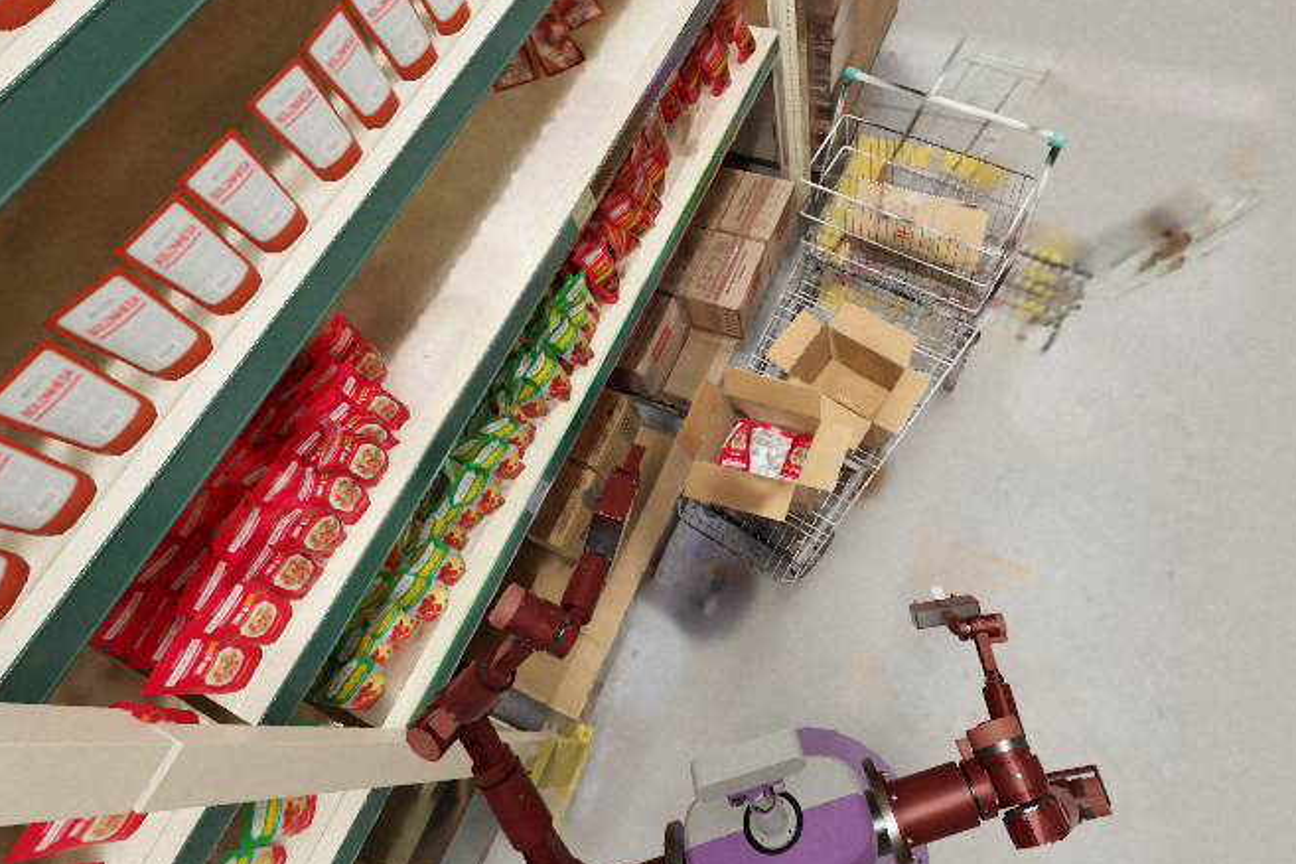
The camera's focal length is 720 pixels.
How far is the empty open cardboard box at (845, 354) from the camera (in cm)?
213.1
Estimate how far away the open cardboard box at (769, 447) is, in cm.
174.7
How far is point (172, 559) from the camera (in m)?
1.24
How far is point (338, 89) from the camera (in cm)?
113.8
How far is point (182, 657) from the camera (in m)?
1.14
